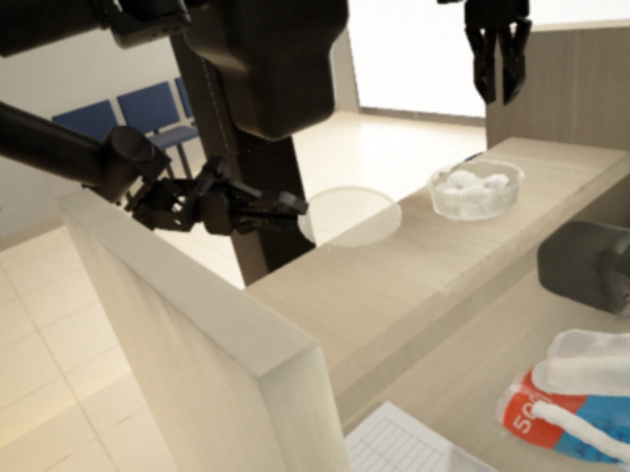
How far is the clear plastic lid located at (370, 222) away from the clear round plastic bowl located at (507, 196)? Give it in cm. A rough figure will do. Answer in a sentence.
The distance separating the clear plastic lid located at (370, 222) and the clear round plastic bowl located at (507, 196) is roughly 23 cm.

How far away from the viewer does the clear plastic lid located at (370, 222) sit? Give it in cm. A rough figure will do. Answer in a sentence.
In camera coordinates, the clear plastic lid located at (370, 222) has a depth of 78 cm.

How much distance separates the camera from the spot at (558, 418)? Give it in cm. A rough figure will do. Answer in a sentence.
Relative to the camera, the spot at (558, 418) sits at a depth of 75 cm.

